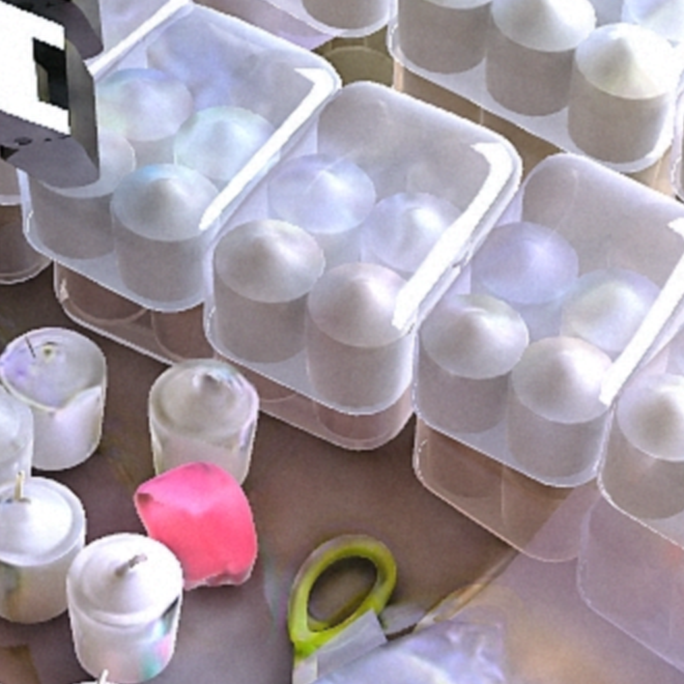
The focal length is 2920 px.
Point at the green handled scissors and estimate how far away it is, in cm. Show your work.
Pixel: (307, 571)
Opposite edges: (288, 618), (389, 553)
Size in pixels = sqrt((389 - 288)**2 + (618 - 553)**2) = 120 px
Physical size ~ 4.4 cm
Distance = focal length * physical size / size in pixels = 2920 * 4.4 / 120 = 107.1 cm
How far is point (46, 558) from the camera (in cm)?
98.9
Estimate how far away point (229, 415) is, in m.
1.035
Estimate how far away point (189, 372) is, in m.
1.045
